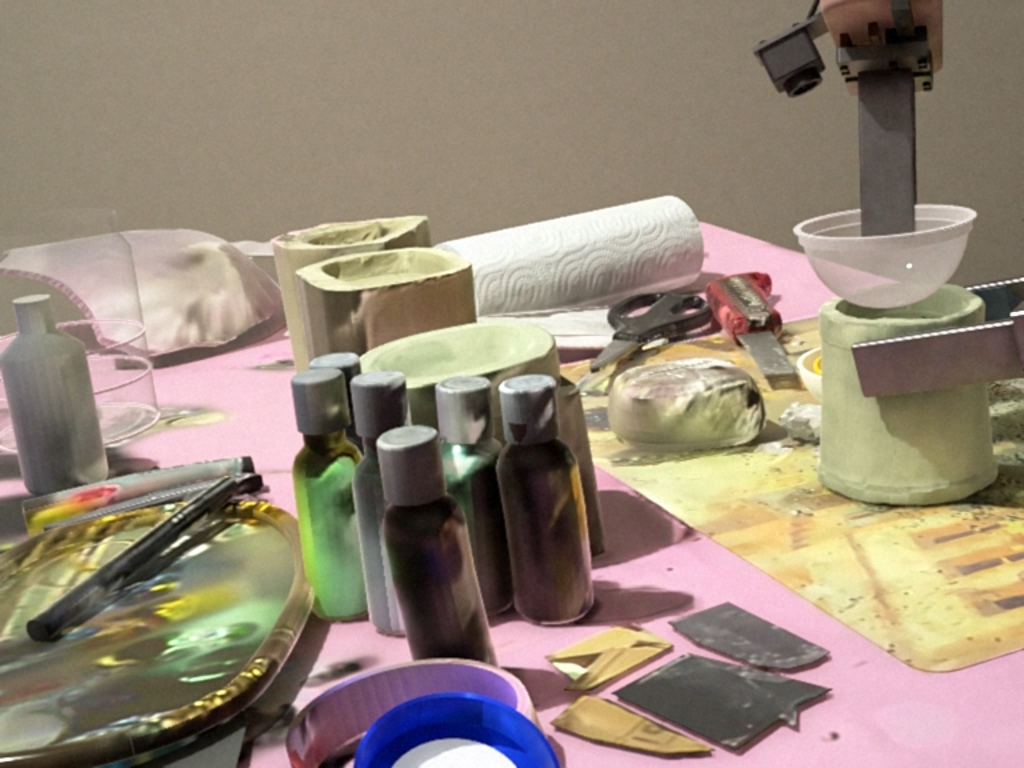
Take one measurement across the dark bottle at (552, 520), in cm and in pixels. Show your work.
Physical size ≈ 2.9 cm
Edge pixels: (506, 527), (585, 516)
Size in the image = √((585 − 506)² + (527 − 516)²) = 80 px
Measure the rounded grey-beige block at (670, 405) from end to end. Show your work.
Physical size ≈ 7.6 cm
Edge pixels: (608, 411), (763, 398)
Size in the image = √((763 − 608)² + (411 − 398)²) = 156 px
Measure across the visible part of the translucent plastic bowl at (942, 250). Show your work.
Physical size ≈ 6.2 cm
Edge pixels: (809, 263), (963, 252)
Size in the image = √((963 − 809)² + (263 − 252)²) = 154 px
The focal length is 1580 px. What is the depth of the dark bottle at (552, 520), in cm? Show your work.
Distance = focal length × physical size / size in the image = 1580 × 2.9 / 80 = 57.3 cm
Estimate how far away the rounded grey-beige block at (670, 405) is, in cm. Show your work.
Distance = focal length × physical size / size in the image = 1580 × 7.6 / 156 = 77.0 cm
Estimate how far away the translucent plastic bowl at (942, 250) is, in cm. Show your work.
Distance = focal length × physical size / size in the image = 1580 × 6.2 / 154 = 63.6 cm
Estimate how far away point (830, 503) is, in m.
0.67
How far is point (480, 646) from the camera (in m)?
0.52
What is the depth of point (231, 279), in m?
1.05
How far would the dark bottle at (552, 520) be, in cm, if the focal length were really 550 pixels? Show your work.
Distance = focal length × physical size / size in the image = 550 × 2.9 / 80 = 19.9 cm
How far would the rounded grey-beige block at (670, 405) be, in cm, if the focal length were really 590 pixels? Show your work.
Distance = focal length × physical size / size in the image = 590 × 7.6 / 156 = 28.7 cm
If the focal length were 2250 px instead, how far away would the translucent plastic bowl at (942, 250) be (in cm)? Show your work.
Distance = focal length × physical size / size in the image = 2250 × 6.2 / 154 = 90.6 cm
